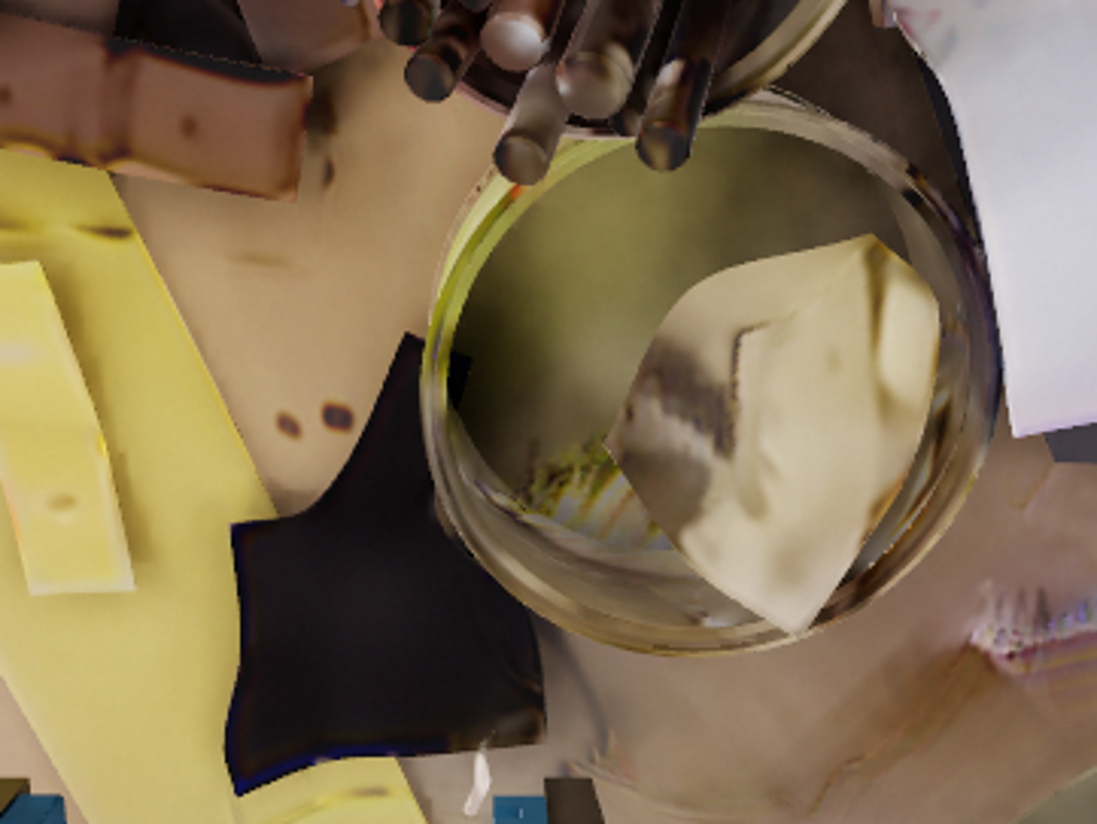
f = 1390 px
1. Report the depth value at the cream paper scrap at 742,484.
Looks like 220 millimeters.
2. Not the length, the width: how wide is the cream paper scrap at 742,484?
I'd estimate 47 millimeters.
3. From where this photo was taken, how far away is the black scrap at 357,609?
Looks like 269 millimeters.
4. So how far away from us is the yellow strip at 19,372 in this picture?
The camera is 252 millimeters from the yellow strip at 19,372.
